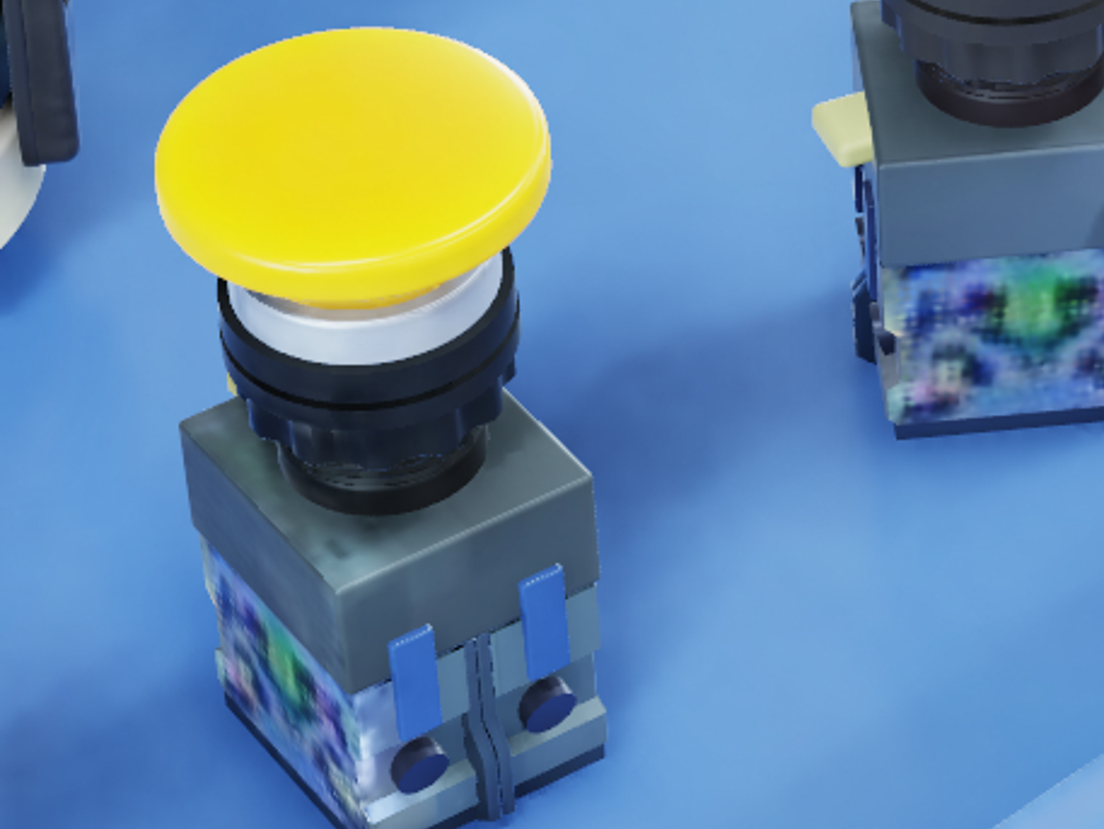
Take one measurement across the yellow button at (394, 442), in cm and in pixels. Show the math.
Actual size ≈ 3.6 cm
Endpoints: (183, 470), (540, 424)
Size in the image = √((540 − 183)² + (470 − 424)²) = 360 px
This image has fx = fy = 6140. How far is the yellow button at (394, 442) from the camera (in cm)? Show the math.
Depth = focal length × actual size / size in the image = 6140 × 3.6 / 360 = 61.4 cm
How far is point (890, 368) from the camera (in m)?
0.66
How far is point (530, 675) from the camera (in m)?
0.61
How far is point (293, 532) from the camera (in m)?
0.60
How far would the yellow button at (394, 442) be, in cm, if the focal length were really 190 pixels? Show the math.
Depth = focal length × actual size / size in the image = 190 × 3.6 / 360 = 1.9 cm
